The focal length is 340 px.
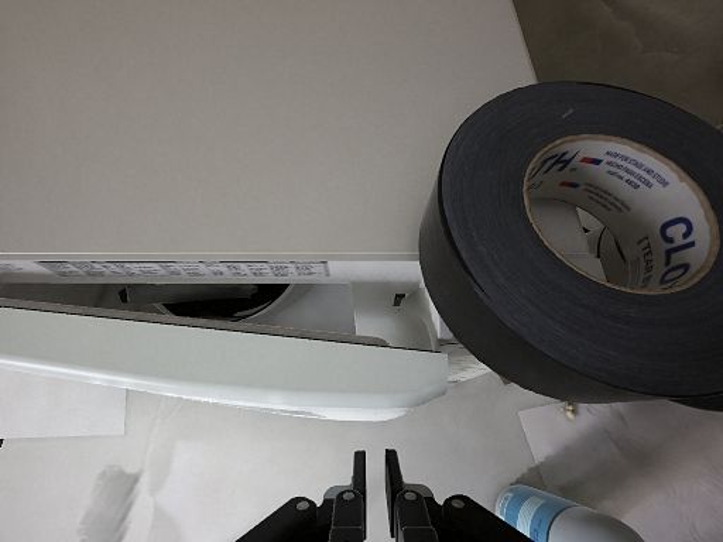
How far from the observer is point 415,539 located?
114 mm

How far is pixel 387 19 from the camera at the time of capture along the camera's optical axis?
0.936 ft

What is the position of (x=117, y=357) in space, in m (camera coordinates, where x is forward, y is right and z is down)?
(0.172, -0.123, 0.044)

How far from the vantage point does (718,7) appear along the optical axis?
40.8 centimetres

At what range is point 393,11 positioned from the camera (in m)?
0.29

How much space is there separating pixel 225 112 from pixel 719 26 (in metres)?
0.61

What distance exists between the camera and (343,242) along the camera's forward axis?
0.20 meters

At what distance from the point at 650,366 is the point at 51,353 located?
0.26 metres

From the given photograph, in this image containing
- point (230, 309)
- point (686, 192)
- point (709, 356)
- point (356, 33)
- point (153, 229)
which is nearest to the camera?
point (709, 356)

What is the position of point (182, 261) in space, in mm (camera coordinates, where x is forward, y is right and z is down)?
(196, -103, -5)

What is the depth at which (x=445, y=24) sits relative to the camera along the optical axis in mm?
281

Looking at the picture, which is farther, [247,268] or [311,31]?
[311,31]

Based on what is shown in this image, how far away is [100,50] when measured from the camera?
0.27 meters

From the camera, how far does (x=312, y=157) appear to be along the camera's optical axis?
0.22m

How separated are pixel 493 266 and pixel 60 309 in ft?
0.79

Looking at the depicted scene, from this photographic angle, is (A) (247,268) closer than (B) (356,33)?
Yes

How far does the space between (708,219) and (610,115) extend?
0.06 meters
